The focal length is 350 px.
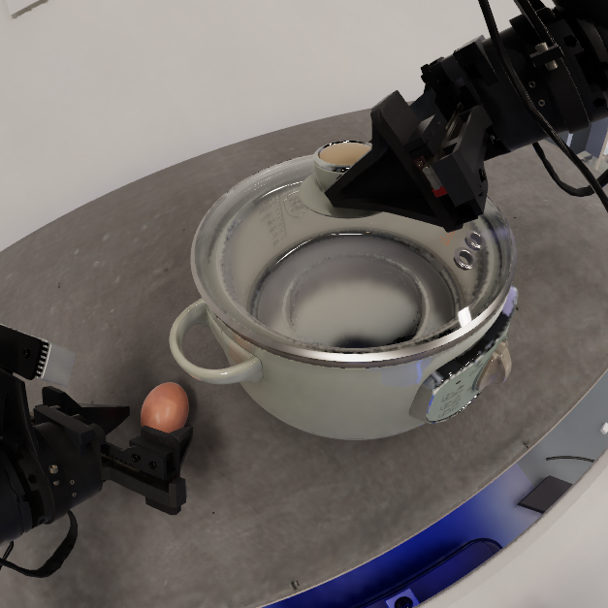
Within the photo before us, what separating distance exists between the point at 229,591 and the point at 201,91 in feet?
2.59

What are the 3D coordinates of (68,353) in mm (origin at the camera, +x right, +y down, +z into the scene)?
(-129, 27, 159)

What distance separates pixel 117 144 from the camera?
1.982ft

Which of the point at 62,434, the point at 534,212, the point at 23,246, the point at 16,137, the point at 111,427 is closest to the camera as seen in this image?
the point at 62,434

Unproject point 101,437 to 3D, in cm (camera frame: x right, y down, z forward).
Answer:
(-12.3, 8.2, 17.7)

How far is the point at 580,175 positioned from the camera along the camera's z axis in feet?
1.69

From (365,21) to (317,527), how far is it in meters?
0.92

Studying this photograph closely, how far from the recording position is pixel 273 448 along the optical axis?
0.28 m

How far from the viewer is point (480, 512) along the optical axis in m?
0.79

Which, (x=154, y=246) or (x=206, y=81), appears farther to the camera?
(x=206, y=81)

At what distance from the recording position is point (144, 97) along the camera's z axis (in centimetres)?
56.4

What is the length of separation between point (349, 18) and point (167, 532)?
94.0 cm

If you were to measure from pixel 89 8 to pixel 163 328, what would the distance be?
61.1 centimetres

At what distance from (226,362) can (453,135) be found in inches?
11.50

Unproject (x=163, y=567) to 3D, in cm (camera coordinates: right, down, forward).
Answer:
(-11.6, 21.7, 21.3)

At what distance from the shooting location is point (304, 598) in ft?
2.30

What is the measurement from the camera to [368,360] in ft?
0.54

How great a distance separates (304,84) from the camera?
2.252ft

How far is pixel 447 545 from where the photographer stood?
2.443 ft

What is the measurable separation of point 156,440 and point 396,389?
5.81 inches

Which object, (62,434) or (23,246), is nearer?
(62,434)

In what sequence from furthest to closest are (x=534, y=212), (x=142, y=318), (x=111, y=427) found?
1. (x=534, y=212)
2. (x=142, y=318)
3. (x=111, y=427)

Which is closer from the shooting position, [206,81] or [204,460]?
[204,460]
